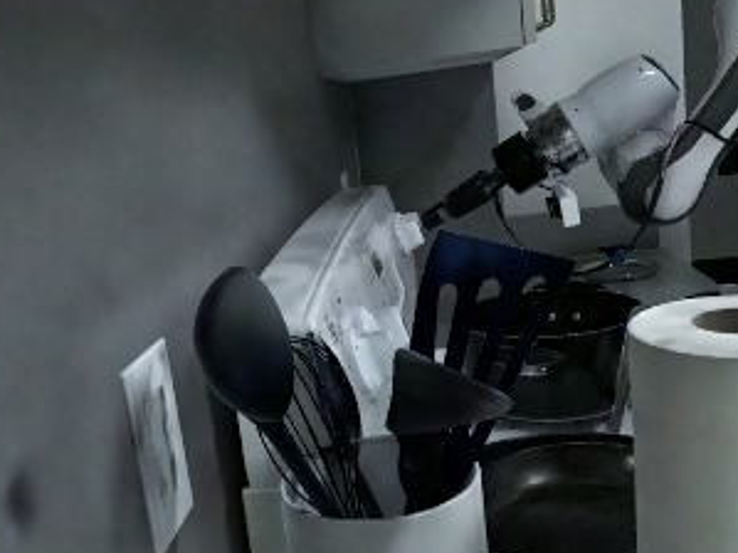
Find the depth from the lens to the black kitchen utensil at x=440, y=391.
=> 39.1 cm
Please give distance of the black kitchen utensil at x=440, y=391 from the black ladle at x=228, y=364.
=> 10.2 cm
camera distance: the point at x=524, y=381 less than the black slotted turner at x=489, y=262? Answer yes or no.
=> no
